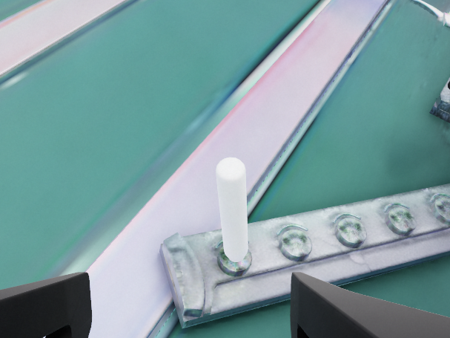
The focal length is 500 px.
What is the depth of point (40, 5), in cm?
36.9
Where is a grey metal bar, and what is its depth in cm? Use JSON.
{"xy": [331, 256], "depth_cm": 24.6}
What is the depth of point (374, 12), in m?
0.448
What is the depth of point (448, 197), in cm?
29.0
